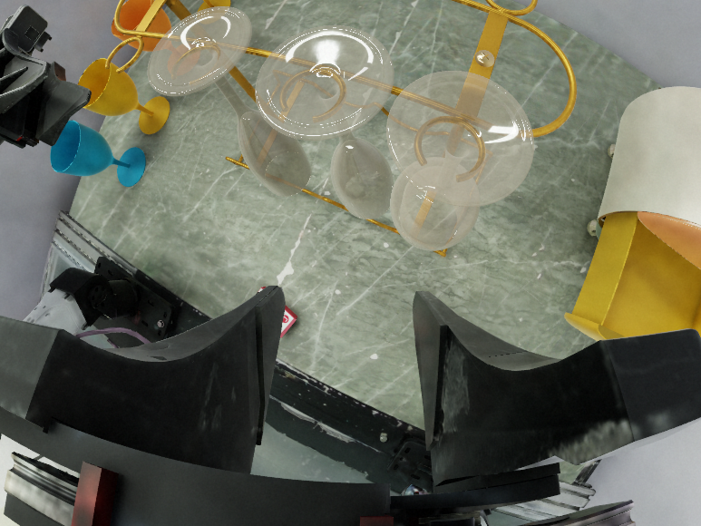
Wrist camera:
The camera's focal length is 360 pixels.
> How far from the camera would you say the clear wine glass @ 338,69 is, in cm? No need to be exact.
Roughly 16 cm.
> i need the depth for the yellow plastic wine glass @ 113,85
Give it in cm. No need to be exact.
Close to 40 cm.
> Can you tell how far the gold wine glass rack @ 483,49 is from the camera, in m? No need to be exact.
The gold wine glass rack @ 483,49 sits about 0.16 m away.
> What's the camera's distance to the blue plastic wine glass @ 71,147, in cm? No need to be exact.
The depth is 44 cm.
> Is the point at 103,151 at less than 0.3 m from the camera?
no
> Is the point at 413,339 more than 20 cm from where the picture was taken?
yes
